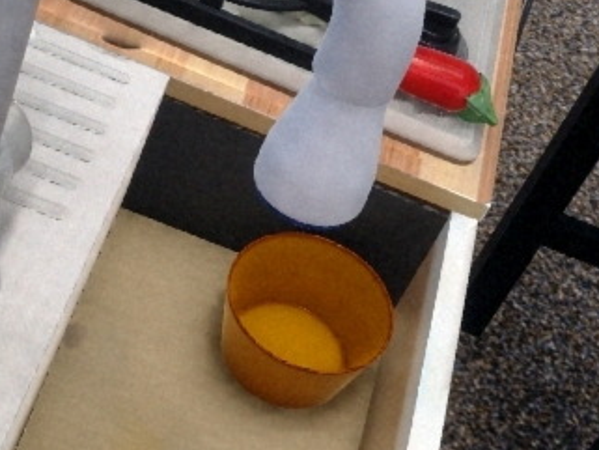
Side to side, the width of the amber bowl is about 83 mm.
